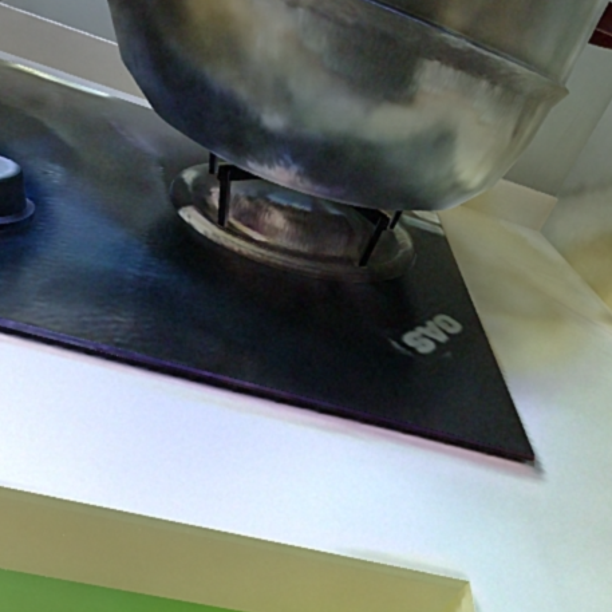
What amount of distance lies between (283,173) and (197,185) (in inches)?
5.57

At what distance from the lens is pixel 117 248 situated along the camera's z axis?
26.9 centimetres

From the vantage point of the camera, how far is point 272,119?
0.757 ft

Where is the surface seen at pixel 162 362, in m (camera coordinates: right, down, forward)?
(-0.063, 0.025, 0.201)

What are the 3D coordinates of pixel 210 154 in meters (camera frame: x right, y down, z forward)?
(-0.081, -0.132, 0.394)

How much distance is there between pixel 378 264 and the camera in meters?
0.34

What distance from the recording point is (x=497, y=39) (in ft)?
0.67

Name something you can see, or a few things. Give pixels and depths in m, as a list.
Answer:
- pan support (228, 174): 0.297 m

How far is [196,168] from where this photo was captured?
1.319 feet

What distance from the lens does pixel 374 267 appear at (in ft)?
1.08

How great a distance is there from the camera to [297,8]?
19.7 cm

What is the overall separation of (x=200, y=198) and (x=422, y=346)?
21.1cm

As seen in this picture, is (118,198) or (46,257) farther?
(118,198)

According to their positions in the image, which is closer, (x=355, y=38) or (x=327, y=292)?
(x=355, y=38)

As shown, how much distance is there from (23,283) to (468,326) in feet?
0.86

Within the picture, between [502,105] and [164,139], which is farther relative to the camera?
[164,139]

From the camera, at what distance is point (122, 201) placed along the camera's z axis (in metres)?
0.32

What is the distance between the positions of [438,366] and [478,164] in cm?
12.6
